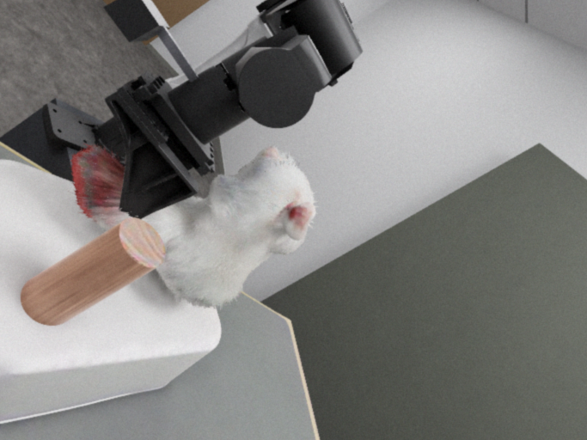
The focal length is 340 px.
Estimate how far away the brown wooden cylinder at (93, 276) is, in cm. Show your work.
Physical span ≈ 4.2 cm
Edges: (77, 249), (106, 297)
Span in the image = √((106 - 77)² + (297 - 249)²) = 56 px
Depth = focal length × physical span / span in the image = 340 × 4.2 / 56 = 25.5 cm
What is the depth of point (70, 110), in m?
0.564
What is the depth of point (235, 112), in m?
0.311
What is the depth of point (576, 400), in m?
1.184
